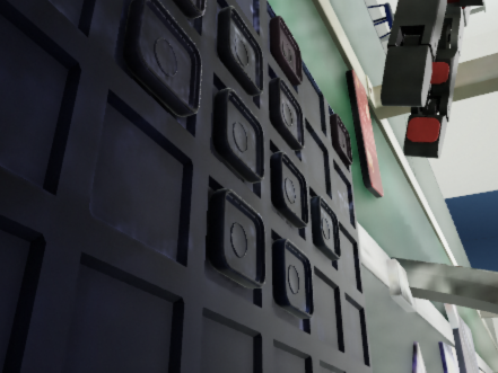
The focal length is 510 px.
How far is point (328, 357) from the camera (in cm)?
33.6
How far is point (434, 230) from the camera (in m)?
1.439
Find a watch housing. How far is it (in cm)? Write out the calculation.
Pixel: (295, 192)
Edges: (285, 152), (291, 223)
Size in pixels = √((291 - 285)² + (223 - 152)²) = 71 px
Physical size ≈ 4.7 cm
Distance = focal length × physical size / size in pixels = 510 × 4.7 / 71 = 33.8 cm
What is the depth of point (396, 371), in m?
0.594
